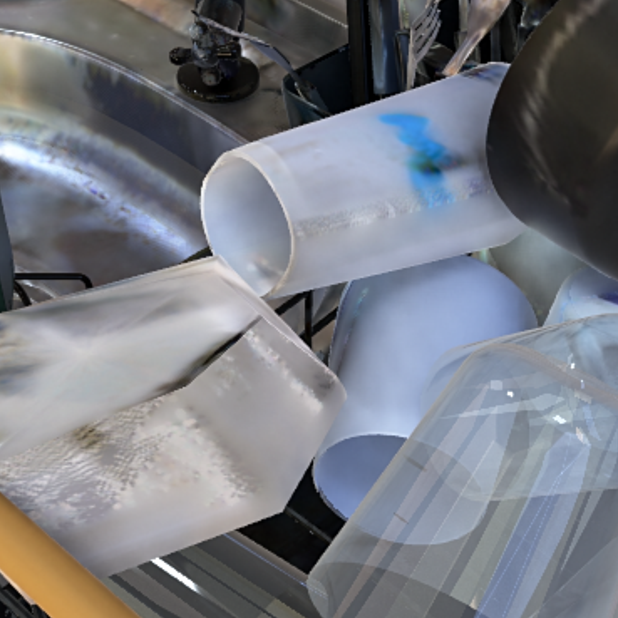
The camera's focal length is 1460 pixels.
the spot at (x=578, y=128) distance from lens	19.2 in
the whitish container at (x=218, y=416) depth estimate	18.3 in
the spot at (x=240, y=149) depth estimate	20.6 in
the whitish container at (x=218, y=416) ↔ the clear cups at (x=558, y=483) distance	4.3 in
